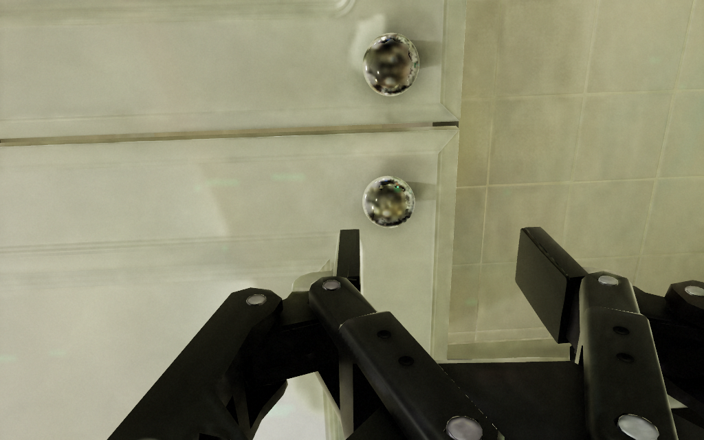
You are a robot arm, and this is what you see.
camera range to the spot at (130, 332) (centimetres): 31.9
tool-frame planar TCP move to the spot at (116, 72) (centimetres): left 15.5, up 5.1
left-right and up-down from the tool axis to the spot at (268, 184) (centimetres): left 7.9, down 1.3
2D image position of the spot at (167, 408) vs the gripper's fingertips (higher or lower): lower
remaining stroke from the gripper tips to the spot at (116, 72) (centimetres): 11.3
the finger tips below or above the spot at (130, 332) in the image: above
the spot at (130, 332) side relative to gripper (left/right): left
